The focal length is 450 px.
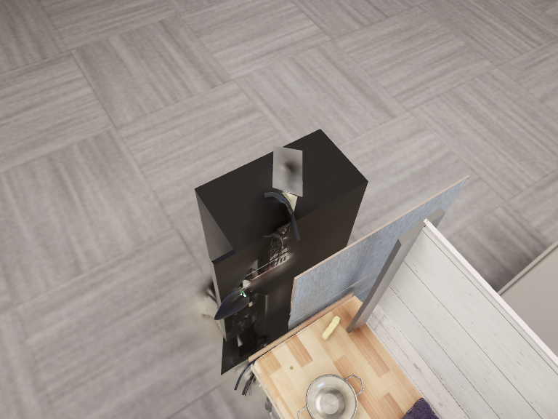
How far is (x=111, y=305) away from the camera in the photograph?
5.218ft

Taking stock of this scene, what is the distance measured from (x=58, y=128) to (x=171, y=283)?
37.25 inches

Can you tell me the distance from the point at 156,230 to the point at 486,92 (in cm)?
170.9

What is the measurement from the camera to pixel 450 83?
2266 mm

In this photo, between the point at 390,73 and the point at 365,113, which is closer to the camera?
the point at 365,113

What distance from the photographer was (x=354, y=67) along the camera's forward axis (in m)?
2.31

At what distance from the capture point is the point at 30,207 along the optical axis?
5.887 ft

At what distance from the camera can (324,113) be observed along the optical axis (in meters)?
2.12

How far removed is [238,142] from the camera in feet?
6.60

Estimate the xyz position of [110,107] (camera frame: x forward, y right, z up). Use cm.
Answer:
(210.1, -78.1, 47.4)

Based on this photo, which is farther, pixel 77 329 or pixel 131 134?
pixel 131 134

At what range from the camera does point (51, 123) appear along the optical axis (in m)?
2.04

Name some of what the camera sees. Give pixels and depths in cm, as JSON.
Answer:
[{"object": "silver metal container", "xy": [322, 392], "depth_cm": 88.7}]

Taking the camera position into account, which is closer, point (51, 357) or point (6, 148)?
point (51, 357)

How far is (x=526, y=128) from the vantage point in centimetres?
211.7

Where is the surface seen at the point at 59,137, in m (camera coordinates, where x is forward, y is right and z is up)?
(1.994, -0.969, 0.319)

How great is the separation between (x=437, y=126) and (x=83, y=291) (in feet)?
5.44

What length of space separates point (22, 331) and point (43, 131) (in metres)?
0.91
